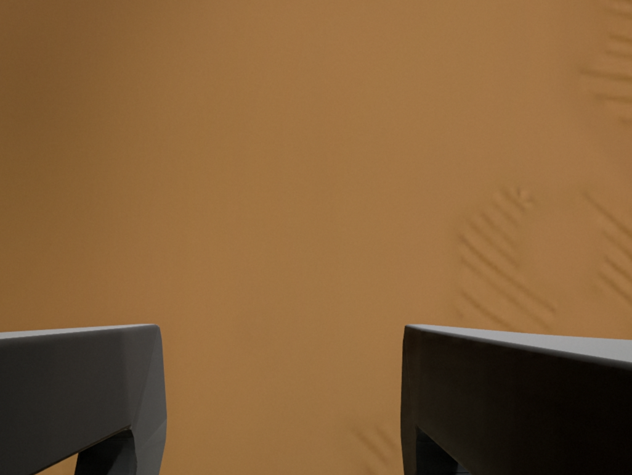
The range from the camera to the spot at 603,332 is 8.0in.
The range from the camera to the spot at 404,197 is 8.0in.
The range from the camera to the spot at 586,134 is 8.2in.
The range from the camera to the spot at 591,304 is 8.0in.
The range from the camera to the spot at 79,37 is 8.0in.
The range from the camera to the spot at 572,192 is 8.1in.
